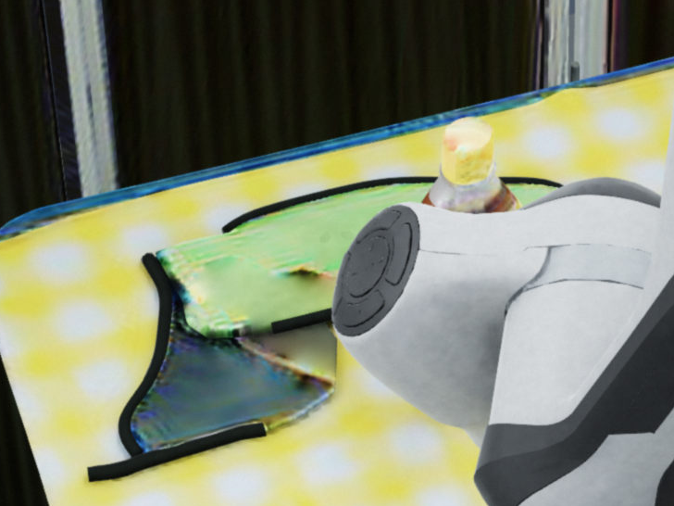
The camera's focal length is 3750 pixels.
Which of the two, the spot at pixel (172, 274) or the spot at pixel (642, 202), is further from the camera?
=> the spot at pixel (172, 274)
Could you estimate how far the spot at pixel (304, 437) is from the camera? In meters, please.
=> 2.20 m
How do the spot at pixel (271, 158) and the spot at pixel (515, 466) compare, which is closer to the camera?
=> the spot at pixel (515, 466)
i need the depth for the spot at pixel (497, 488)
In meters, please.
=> 1.72 m
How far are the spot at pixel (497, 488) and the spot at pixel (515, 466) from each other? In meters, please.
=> 0.02 m
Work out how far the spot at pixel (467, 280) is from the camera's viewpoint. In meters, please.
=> 1.76 m
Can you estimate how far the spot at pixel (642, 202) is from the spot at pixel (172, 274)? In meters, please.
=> 0.58 m
